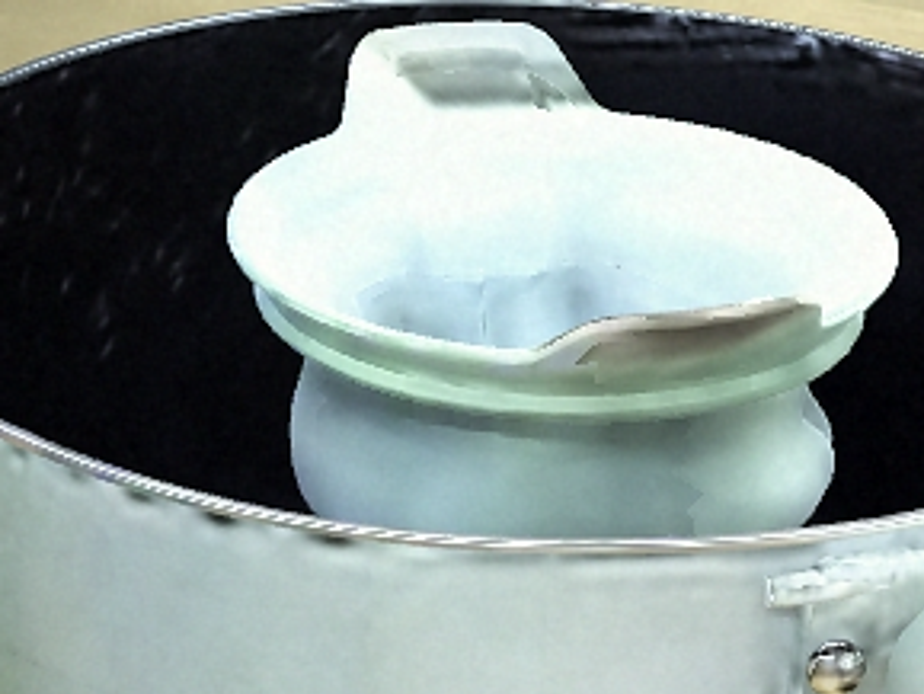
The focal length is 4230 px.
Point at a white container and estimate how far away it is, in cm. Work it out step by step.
Pixel: (682, 279)
Endpoints: (249, 279), (892, 279)
Size in pixels = 892 − 249 = 643 px
Physical size ≈ 7.2 cm
Distance = focal length × physical size ÷ size in pixels = 4230 × 7.2 ÷ 643 = 47.4 cm
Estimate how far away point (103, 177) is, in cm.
54.3
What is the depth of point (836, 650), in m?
0.42
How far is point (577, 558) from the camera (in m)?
0.42
